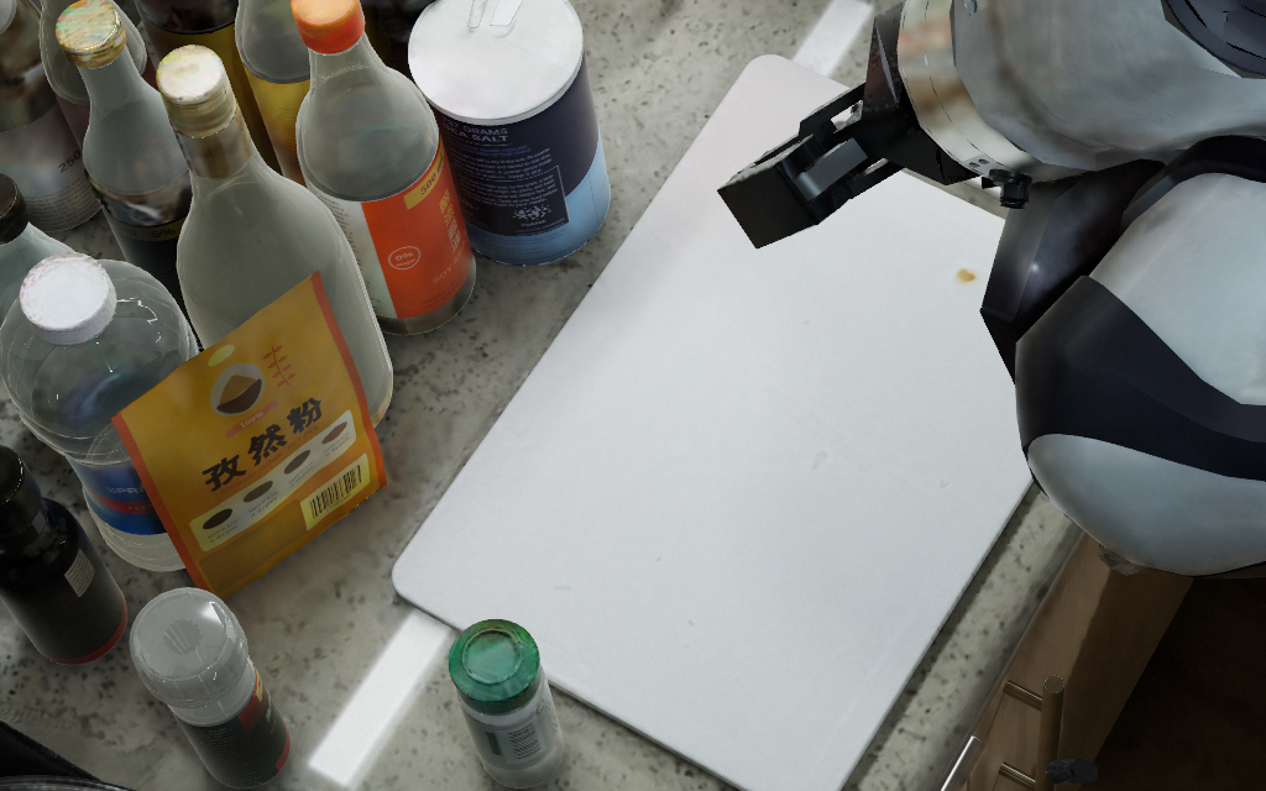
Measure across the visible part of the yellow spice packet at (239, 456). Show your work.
Real size ~ 11.7 cm
Endpoints: (157, 513), (359, 375)
Size in the image = sqrt((359 - 157)**2 + (513 - 375)**2) = 245 px
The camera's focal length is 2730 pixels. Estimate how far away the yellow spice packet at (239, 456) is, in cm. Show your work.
Distance = focal length * real size / size in the image = 2730 * 11.7 / 245 = 130.4 cm
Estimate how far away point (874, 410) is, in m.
1.368
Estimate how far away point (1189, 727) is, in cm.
217.2
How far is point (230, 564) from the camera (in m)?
1.339
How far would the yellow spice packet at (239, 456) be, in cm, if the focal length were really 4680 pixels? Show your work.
Distance = focal length * real size / size in the image = 4680 * 11.7 / 245 = 223.5 cm
